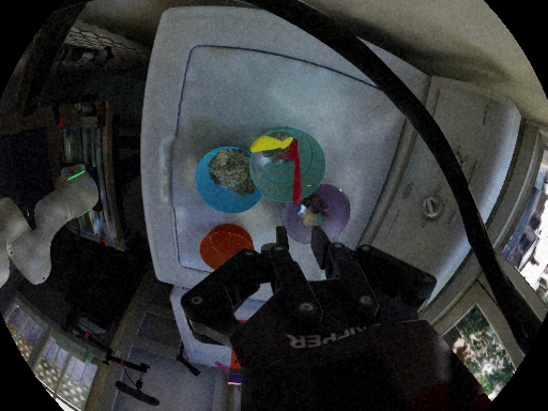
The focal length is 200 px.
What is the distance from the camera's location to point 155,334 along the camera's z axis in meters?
1.067

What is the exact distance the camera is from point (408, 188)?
35.2cm

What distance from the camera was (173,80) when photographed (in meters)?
0.285

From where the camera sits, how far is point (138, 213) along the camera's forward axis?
1431 millimetres

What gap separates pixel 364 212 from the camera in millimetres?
423

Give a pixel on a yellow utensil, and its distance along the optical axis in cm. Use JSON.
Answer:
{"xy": [256, 146], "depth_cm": 18.4}

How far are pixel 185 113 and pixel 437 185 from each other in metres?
0.486

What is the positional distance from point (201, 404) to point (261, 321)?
1.395 metres

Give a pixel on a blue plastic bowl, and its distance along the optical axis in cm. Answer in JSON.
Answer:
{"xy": [206, 191], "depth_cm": 35.0}

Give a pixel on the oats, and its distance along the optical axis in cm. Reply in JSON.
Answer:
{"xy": [214, 161], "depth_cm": 33.8}

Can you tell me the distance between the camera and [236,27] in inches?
9.75

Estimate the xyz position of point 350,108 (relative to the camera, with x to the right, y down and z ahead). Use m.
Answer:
(0.138, -0.175, 0.319)

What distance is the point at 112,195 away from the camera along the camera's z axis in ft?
1.902

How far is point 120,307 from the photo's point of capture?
101.5 cm

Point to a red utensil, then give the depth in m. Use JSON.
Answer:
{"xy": [292, 147], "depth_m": 0.305}

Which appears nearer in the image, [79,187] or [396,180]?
[396,180]

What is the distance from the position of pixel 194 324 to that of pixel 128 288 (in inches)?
63.67

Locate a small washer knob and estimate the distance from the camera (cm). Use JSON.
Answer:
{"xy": [435, 203], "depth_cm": 29.8}

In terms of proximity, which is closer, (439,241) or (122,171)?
(439,241)

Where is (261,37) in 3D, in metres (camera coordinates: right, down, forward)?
(-0.021, -0.285, 0.261)

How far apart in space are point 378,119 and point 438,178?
0.533ft

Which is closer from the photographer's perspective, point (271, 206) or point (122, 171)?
point (271, 206)
